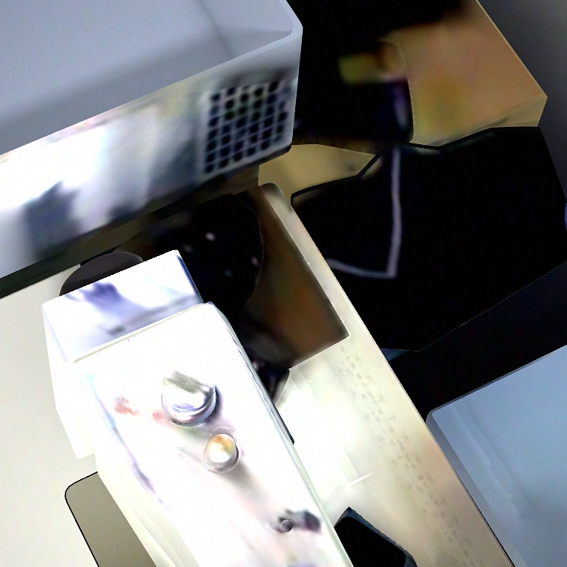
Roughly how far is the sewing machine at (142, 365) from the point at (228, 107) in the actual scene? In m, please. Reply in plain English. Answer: Straight line: 0.34m.
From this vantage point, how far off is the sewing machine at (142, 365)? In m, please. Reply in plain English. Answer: I'd estimate 1.12m.
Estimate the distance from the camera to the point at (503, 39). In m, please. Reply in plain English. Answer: About 1.73m from the camera.
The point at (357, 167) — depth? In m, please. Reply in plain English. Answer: It's 1.64m away.
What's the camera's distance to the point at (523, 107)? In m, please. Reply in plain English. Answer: That's 1.69m.
